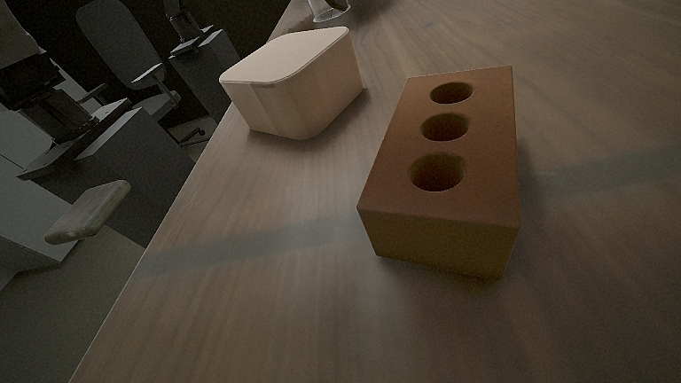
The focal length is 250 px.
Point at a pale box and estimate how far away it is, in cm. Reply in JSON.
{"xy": [303, 91], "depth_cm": 19.0}
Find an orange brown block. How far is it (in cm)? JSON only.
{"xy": [449, 186], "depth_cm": 11.6}
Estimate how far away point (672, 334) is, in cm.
7.8
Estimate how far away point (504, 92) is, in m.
0.117
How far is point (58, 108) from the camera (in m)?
0.377
